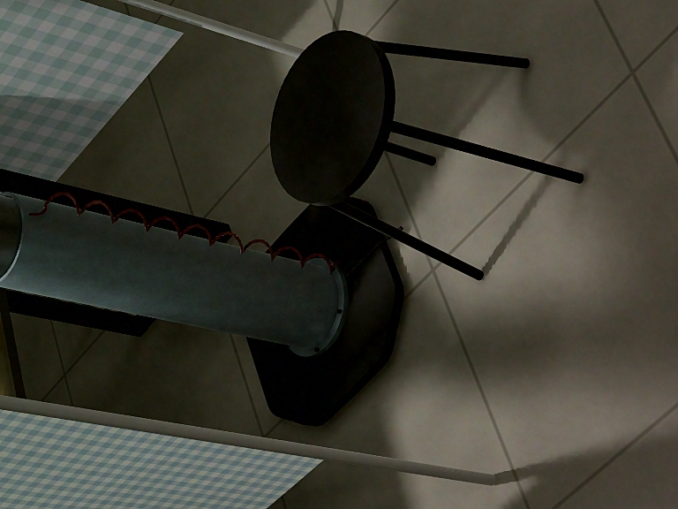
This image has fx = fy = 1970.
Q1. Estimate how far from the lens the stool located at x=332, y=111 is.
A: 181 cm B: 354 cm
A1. B

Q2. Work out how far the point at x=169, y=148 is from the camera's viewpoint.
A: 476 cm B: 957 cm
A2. A

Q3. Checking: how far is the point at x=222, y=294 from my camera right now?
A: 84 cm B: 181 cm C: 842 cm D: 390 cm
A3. D

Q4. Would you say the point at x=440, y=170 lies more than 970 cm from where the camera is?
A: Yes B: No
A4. B

